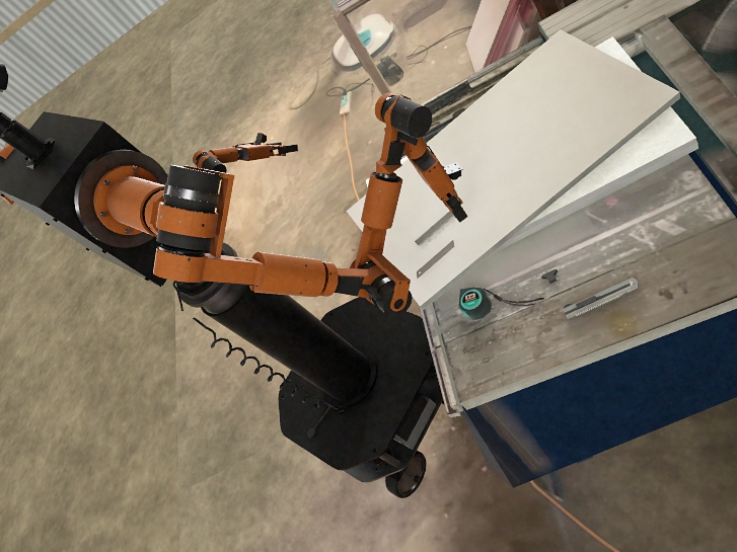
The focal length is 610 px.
> Please compare the white board located at (x=610, y=173) and the leaning pink panel located at (x=500, y=43) and say which is nearer to the camera.
white board
> What is the distance between the camera and pixel (x=646, y=108)? Answer in feet. Number only.
4
> how far away is pixel (x=428, y=292) from the camera in this shot
Answer in feet. Number only.
4
> distance pixel (x=543, y=420) and the leaning pink panel located at (x=500, y=43)
Answer in feet. Number only.
6
